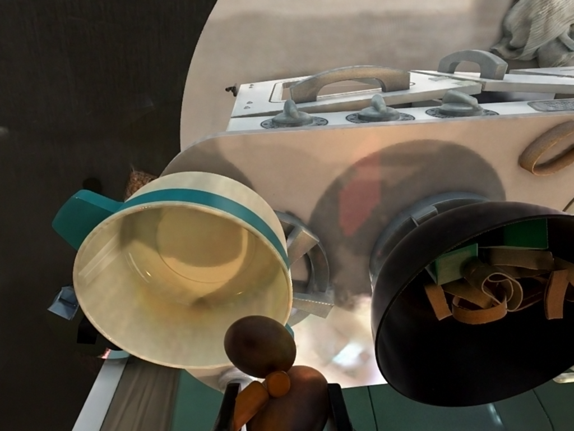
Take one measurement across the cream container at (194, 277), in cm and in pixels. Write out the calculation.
Physical size ~ 12.5 cm
Opposite edges: (75, 291), (287, 254)
Apparent size = sqrt((287 - 75)**2 + (291 - 254)**2) = 215 px
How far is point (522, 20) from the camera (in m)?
0.59
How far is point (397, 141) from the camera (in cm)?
24.6
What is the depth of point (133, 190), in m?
1.46
